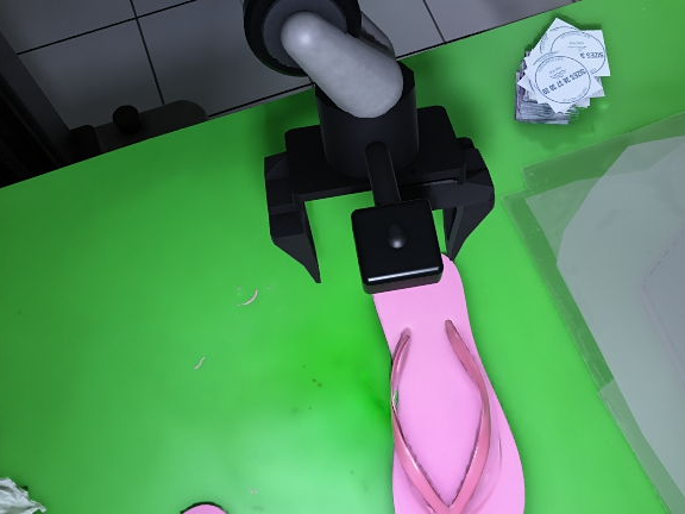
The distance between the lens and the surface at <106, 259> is 0.650 m.
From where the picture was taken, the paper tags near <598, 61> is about 0.663 m away.
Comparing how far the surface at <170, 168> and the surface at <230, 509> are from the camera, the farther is the surface at <170, 168>.
